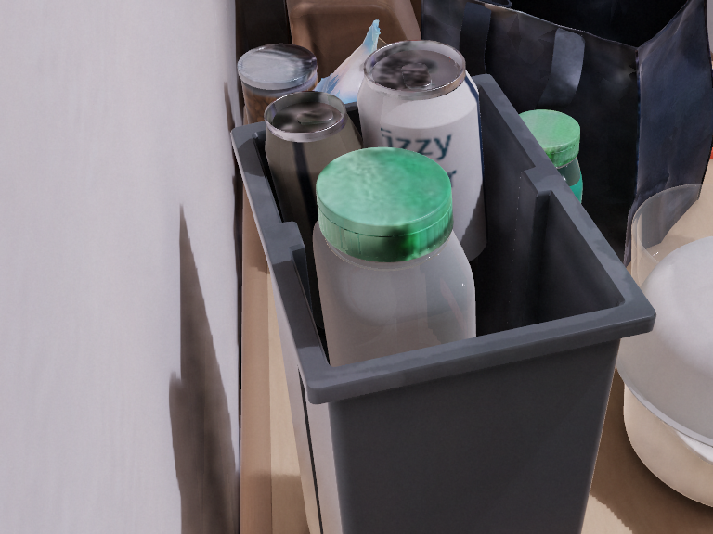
From this vantage point, how far off is the surface at (150,165)? Roughly is fine. -> 0.55 m
From this vantage point, how far off is the surface at (499,400)? Roughly is fine. -> 0.53 m
From this vantage point, how far off is the surface at (417,120)? Roughly is fine. -> 0.59 m
From this vantage point, how far off is the surface at (21,292)? Roughly is fine. -> 0.28 m
From this vantage point, how far off is the surface at (613,384)? Roughly is fine. -> 0.96 m
From this vantage point, how far off is the surface at (401,125)? Roughly is fine. -> 0.59 m
How much distance lies between the surface at (392,26) and the surface at (150,165), point to point? Roughly is fine. -> 0.90 m
Along the viewing direction, how far away is the surface at (392,26)? Roughly is fine. -> 1.41 m
